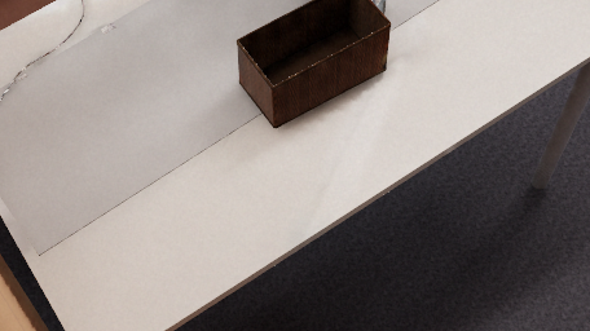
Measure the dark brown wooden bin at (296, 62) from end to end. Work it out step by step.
True size ≈ 30.8 cm
Edges: (244, 90), (385, 15)
Size in the image = √((385 − 244)² + (90 − 15)²) = 160 px
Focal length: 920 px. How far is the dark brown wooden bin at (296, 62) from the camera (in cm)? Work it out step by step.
Depth = focal length × true size ÷ size in the image = 920 × 30.8 ÷ 160 = 177.1 cm
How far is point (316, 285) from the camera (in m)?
2.436
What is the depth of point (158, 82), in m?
1.889
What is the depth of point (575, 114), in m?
2.180
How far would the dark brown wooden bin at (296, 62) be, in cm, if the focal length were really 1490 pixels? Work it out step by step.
Depth = focal length × true size ÷ size in the image = 1490 × 30.8 ÷ 160 = 286.8 cm
